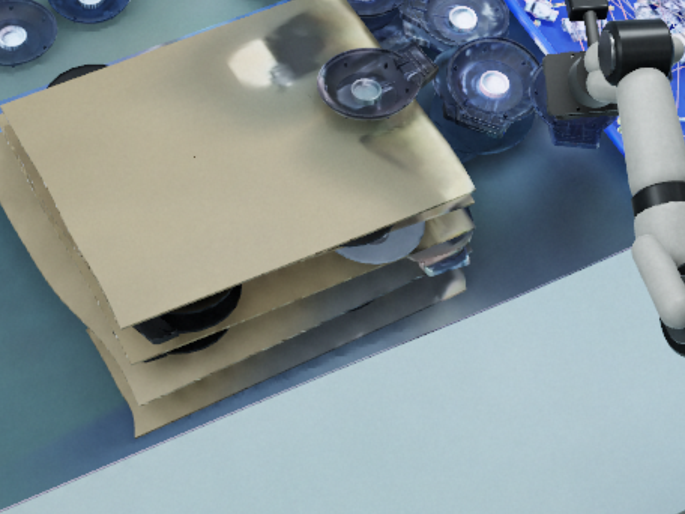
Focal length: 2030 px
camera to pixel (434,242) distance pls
Around 2.17 metres
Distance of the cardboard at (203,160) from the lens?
Around 2.13 metres
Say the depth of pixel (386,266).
Around 2.19 metres
